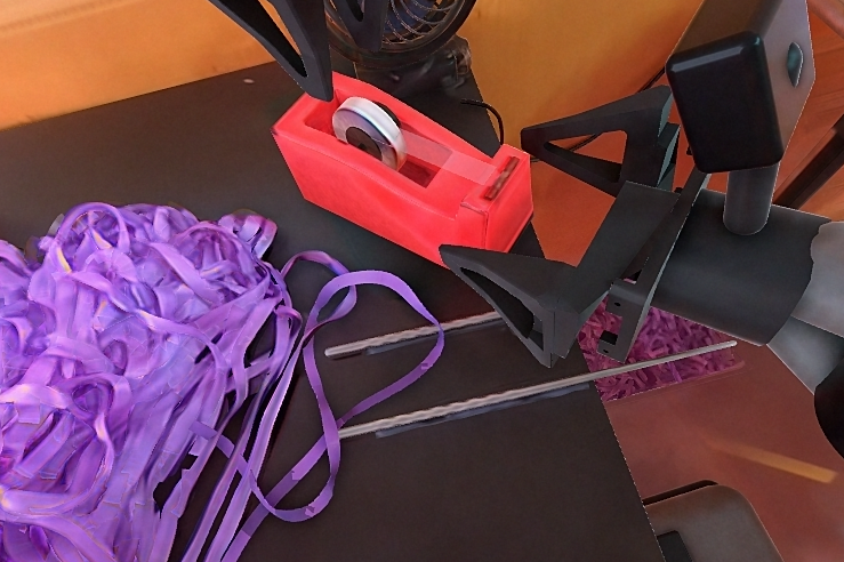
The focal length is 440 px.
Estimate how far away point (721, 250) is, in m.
0.171
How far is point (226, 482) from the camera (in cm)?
24.1
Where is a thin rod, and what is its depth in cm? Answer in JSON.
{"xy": [329, 352], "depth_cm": 26.3}
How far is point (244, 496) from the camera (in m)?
0.237
